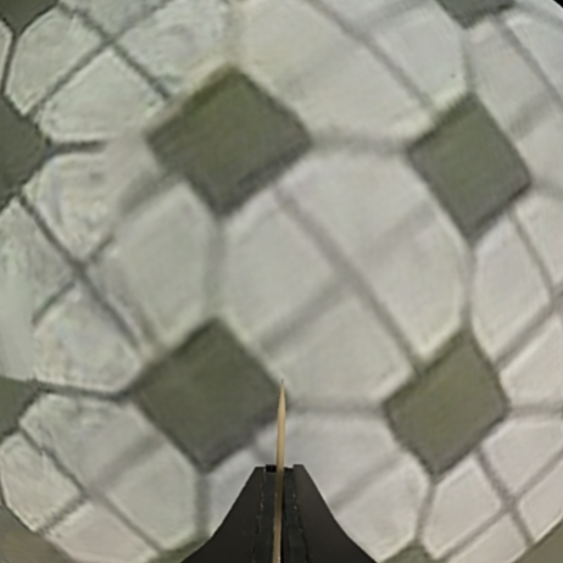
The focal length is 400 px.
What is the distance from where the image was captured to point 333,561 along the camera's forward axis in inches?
1.81

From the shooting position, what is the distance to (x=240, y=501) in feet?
0.224

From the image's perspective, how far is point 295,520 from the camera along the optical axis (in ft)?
0.192

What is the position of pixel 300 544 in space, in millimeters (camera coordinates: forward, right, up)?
(51, 3, -40)

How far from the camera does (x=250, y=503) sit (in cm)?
6.7

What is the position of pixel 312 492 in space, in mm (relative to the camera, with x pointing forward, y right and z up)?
(72, 7, -43)

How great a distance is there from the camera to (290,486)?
75mm

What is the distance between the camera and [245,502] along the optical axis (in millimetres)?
68

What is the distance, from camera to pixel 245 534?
0.055 metres

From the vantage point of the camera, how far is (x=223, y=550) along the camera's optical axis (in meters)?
0.050

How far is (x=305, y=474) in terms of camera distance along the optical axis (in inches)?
3.26
